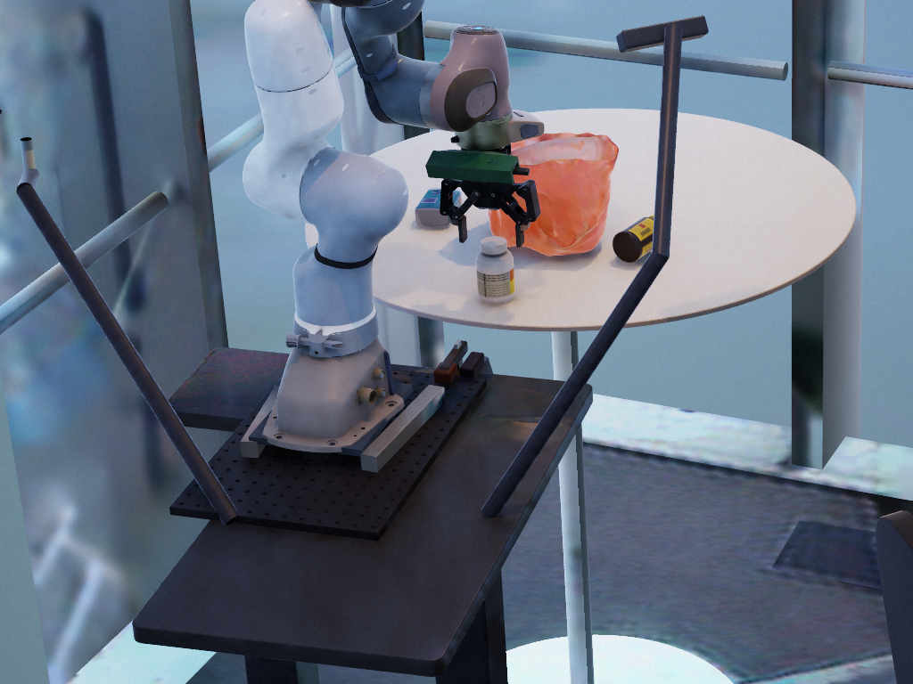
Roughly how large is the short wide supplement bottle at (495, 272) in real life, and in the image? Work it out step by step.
Physical size ~ 7.5 cm
Endpoints: (494, 254), (497, 302)
Size in the image = sqrt((497 - 494)**2 + (302 - 254)**2) = 48 px
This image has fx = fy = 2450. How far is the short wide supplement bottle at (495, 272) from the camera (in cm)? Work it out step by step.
Depth = focal length * physical size / size in the image = 2450 * 7.5 / 48 = 382.8 cm
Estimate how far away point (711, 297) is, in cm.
371.9
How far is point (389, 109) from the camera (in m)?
3.559
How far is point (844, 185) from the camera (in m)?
4.077
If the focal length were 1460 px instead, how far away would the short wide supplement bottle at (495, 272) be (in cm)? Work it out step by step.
Depth = focal length * physical size / size in the image = 1460 * 7.5 / 48 = 228.1 cm
